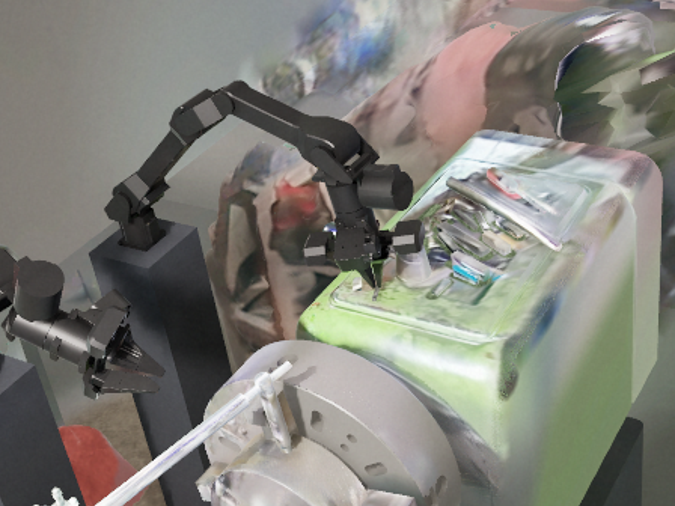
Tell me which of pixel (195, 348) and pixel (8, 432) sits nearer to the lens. pixel (8, 432)
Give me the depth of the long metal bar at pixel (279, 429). about 1.5 meters
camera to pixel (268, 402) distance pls about 1.5 meters
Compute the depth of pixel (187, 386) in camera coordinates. about 2.1 meters
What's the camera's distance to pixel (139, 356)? about 1.4 meters
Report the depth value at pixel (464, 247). about 1.8 meters
